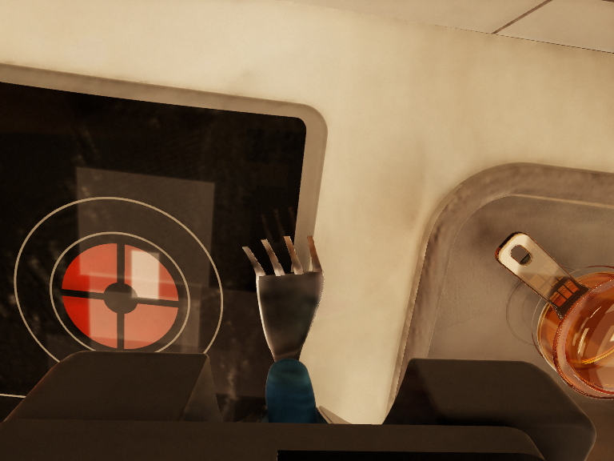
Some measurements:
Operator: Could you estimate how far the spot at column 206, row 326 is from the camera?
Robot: 15.5 cm
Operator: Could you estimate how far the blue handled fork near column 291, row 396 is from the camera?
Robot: 12.7 cm
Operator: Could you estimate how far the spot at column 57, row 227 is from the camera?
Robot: 14.3 cm
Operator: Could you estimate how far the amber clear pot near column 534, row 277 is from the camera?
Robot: 19.8 cm
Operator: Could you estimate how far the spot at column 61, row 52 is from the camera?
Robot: 13.1 cm
